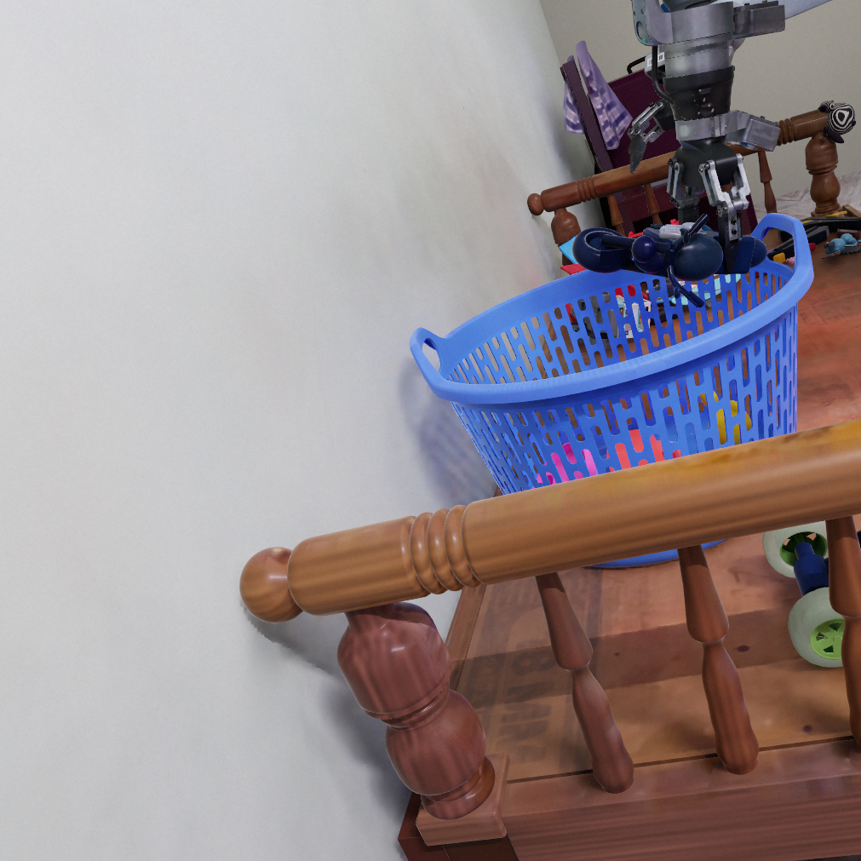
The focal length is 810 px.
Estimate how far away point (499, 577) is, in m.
0.565
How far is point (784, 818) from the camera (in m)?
0.636
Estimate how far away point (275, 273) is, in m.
0.809
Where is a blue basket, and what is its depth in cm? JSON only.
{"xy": [772, 313], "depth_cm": 80.1}
